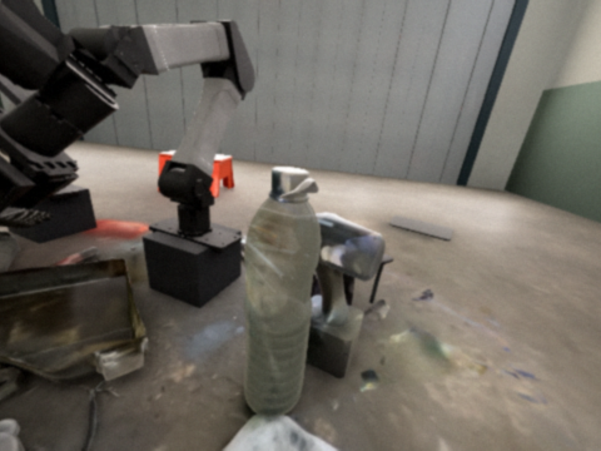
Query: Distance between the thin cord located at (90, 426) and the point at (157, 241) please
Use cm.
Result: Approx. 29.4 centimetres
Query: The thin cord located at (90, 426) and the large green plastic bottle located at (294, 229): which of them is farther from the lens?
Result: The thin cord
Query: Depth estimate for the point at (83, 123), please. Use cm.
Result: Approx. 32.7 centimetres
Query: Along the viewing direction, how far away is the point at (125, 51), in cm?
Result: Approx. 32.7 centimetres
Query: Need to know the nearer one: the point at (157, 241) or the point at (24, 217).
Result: The point at (24, 217)
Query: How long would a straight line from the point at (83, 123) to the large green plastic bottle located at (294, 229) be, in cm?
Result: Approx. 30.2 centimetres
